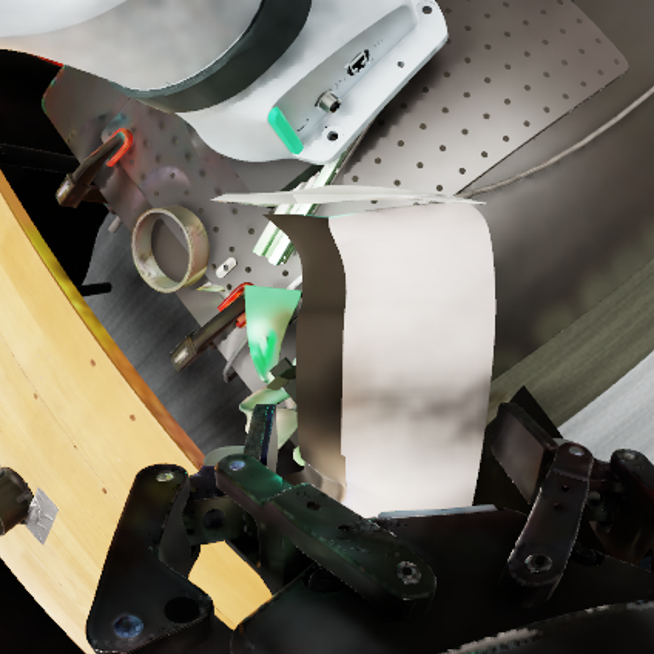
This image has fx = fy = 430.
Input: How far must the end effector travel sideways and vertically to aim directly at the surface at <235, 266> in inches? Reply in plain English.
Output: It needs 3.6 inches to the left and 1.2 inches up.
Input: What distance lies between the surface at <111, 43> and the tips of the gripper in inches? Reply in plain English.
Output: 7.4 inches away.
Input: Lateral offset, tool tip to the surface at <372, 270> in inches? Reply in plain English.
Output: 0.1 inches to the left, approximately.
Input: Where is the surface at <372, 270> vertically relative to where my hand is pointing, in the wrist camera image in inches? Reply in plain English.
Output: It's 2.1 inches up.
